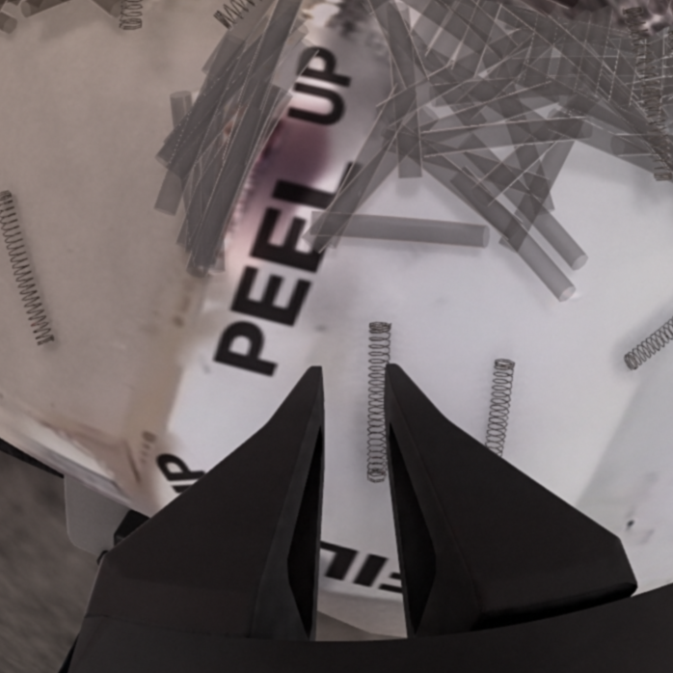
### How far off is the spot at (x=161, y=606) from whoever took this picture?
3.9 cm.

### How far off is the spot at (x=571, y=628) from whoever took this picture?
3.6 cm.

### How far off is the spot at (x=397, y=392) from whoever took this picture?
9.3 cm.

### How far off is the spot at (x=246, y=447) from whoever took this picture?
7.2 cm.

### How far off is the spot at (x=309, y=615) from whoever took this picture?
8.4 cm.

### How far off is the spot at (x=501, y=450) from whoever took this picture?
15.5 cm.

